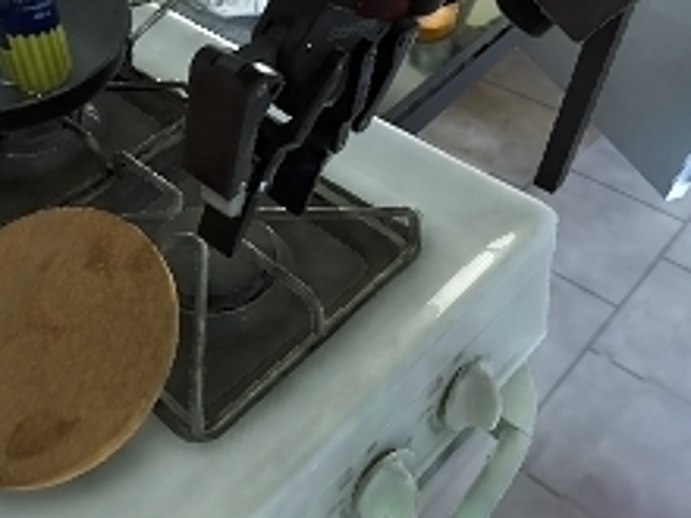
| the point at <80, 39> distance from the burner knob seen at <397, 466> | 43 cm. |
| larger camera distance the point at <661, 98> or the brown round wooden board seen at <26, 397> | The point at <661, 98>. |
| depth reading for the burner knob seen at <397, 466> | 47 cm. |
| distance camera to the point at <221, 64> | 25 cm. |
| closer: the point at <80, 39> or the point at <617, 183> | The point at <80, 39>. |
